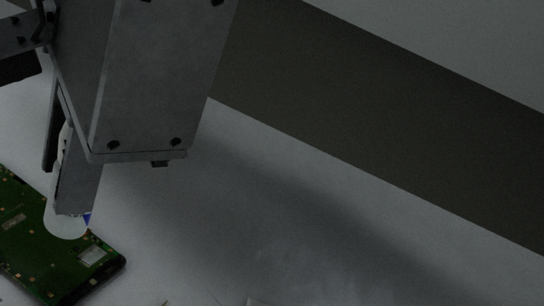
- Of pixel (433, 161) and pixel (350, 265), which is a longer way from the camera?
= pixel (433, 161)
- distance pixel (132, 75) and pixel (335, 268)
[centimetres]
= 31.3
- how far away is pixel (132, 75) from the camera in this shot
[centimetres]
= 26.5
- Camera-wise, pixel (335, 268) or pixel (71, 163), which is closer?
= pixel (71, 163)
